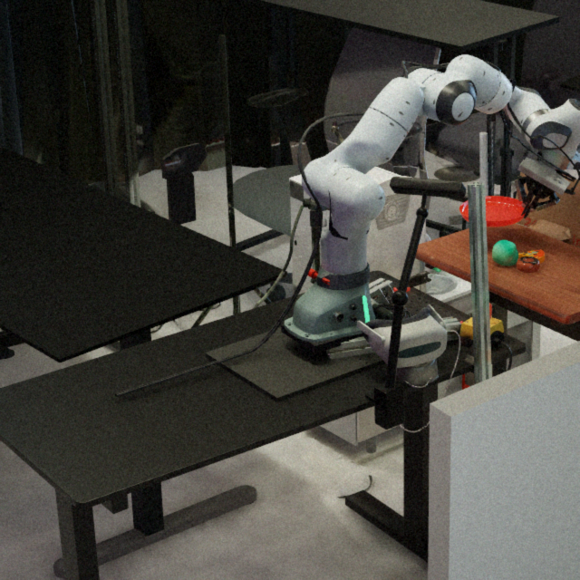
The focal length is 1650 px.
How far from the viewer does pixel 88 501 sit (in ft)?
11.091

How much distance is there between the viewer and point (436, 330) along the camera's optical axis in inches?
148.41

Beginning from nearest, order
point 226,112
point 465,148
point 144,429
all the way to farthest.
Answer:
point 144,429, point 226,112, point 465,148

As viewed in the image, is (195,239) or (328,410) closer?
(328,410)

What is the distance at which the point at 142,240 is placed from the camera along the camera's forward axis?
4654mm

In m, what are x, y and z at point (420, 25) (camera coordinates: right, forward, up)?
(0.434, 5.458, 0.876)

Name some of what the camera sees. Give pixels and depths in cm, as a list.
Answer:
- green ball (510, 257): 428.5 cm

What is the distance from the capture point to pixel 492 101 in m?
3.982

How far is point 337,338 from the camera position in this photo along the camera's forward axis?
12.777ft

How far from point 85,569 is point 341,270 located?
90.9 centimetres

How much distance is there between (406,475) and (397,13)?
1926mm

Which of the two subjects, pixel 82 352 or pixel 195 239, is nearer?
pixel 82 352

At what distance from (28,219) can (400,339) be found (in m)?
1.563

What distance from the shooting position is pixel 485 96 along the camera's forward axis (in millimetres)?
3964

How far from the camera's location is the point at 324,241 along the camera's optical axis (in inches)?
152.86

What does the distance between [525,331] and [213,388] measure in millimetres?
1620

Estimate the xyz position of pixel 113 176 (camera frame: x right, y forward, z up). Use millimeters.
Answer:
(-606, 5658, 391)

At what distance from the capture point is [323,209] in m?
4.245
